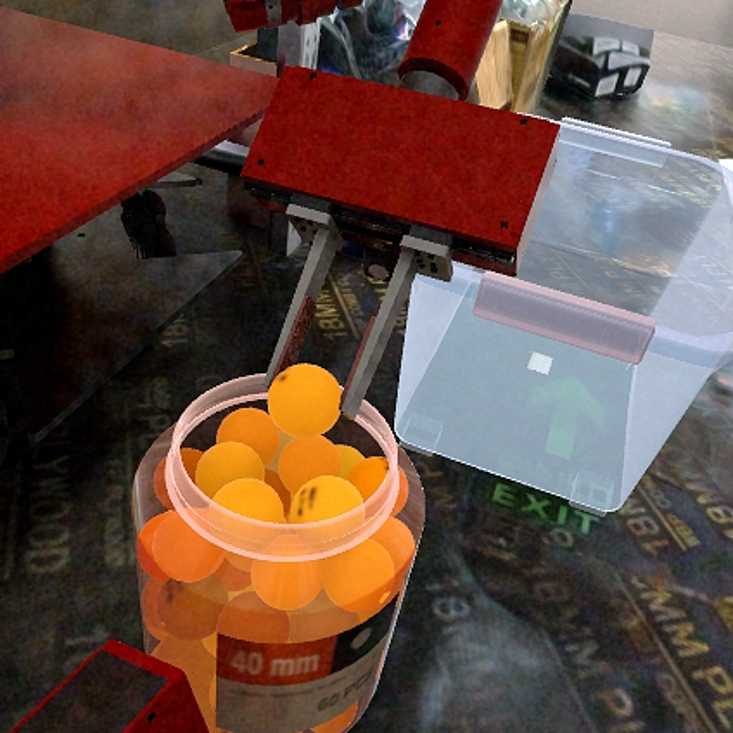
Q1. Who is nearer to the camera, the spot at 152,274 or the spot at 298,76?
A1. The spot at 298,76

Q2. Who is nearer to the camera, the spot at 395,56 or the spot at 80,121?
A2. The spot at 80,121

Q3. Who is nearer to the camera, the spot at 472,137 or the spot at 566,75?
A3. The spot at 472,137

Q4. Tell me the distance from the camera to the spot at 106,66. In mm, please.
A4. 708 millimeters

